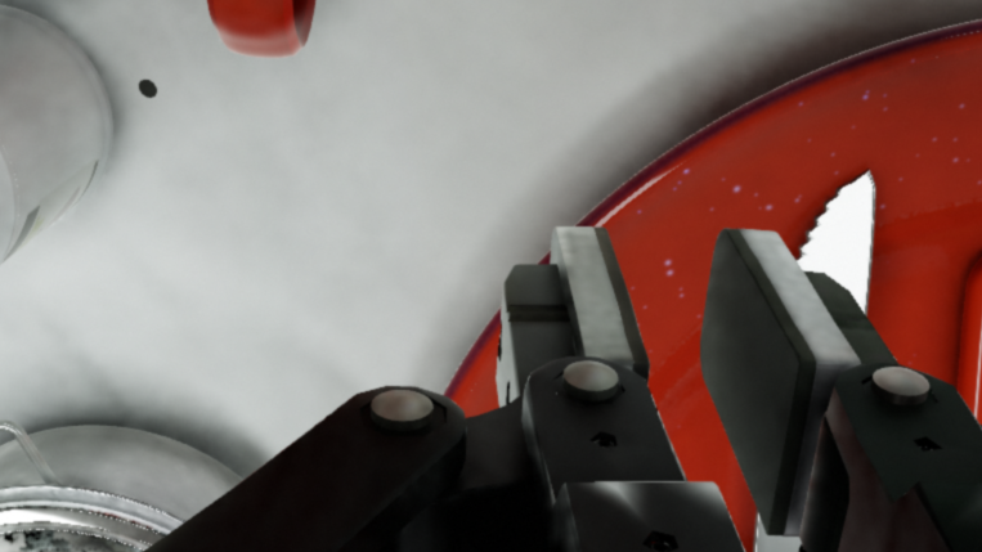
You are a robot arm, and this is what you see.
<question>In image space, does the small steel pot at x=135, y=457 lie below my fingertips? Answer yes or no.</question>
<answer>yes</answer>
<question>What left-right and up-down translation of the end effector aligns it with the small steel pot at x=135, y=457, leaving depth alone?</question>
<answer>87mm left / 70mm down</answer>
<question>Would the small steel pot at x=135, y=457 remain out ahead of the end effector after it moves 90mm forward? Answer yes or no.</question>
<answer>no</answer>
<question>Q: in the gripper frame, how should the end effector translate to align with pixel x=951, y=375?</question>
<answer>78mm right / 56mm down</answer>
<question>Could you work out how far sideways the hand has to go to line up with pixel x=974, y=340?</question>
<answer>78mm right</answer>
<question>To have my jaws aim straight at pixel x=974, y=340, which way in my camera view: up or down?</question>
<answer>down</answer>
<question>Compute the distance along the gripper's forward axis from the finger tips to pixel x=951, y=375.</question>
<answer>approximately 77mm</answer>
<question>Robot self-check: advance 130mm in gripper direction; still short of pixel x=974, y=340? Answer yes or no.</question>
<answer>no</answer>
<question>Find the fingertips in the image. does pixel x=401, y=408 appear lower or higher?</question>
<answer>lower</answer>
